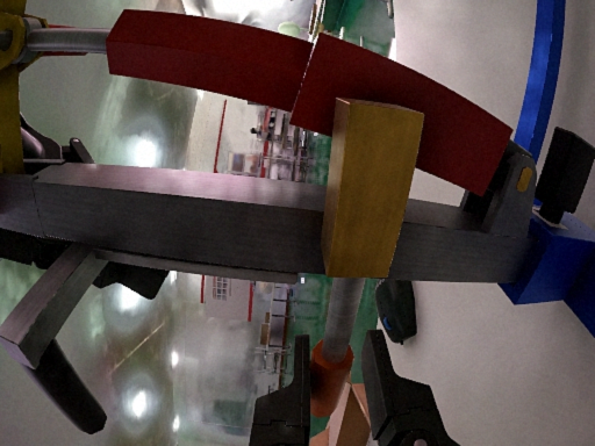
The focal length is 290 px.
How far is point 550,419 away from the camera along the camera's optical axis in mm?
100

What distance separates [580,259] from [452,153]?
8.8cm

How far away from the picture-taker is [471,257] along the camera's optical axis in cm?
8.2

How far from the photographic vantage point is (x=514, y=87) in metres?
0.17

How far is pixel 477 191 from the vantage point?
0.07 metres

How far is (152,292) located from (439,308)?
26.2cm

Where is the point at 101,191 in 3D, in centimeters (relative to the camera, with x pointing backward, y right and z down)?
(-6.7, -5.4, -0.9)

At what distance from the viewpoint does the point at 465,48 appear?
9.08 inches

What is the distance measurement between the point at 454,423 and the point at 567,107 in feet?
0.89

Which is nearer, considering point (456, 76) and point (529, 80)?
point (529, 80)

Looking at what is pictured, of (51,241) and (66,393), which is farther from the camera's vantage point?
(51,241)

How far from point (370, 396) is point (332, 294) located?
0.05 m

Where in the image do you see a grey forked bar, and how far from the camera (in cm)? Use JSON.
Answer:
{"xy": [172, 224], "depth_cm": 7.3}

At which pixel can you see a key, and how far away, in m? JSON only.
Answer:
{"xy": [554, 178], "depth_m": 0.076}

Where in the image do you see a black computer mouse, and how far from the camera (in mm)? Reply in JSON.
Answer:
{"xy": [401, 293], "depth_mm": 317}

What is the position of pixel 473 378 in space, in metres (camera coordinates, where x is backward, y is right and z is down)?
(-0.189, 0.149, 0.132)

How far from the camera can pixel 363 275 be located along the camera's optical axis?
6.1 centimetres

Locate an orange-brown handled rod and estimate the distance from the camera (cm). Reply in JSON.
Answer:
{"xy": [335, 350], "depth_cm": 7.9}

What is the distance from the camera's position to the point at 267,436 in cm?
6.3

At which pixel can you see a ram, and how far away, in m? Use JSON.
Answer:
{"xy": [375, 115], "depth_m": 0.045}

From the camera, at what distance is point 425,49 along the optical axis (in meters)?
0.32

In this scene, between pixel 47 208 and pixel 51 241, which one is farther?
pixel 51 241
